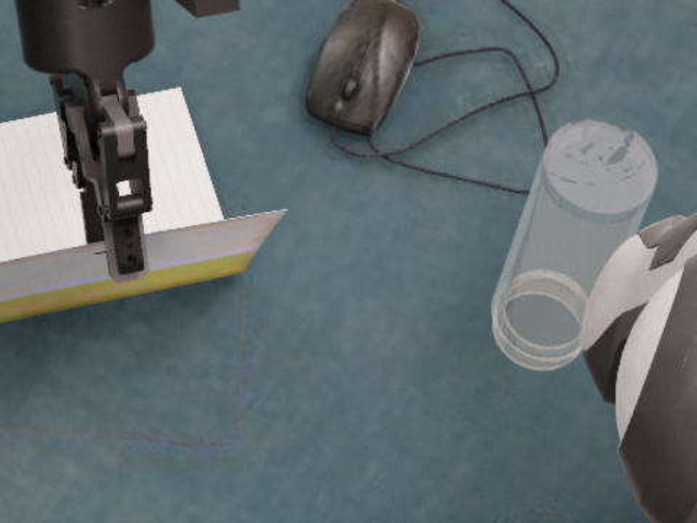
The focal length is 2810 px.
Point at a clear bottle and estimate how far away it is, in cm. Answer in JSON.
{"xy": [533, 294], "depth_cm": 168.4}
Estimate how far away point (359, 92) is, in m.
1.824
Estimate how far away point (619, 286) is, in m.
1.366
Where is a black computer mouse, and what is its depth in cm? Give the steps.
Location: (366, 58)
Opposite edges: (320, 45), (405, 81)
Span in the image = √((405 − 320)² + (81 − 45)²) = 92 px
Physical span ≈ 6.0 cm
Distance = focal length × physical span ÷ span in the image = 2810 × 6.0 ÷ 92 = 183.3 cm
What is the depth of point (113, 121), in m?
1.520
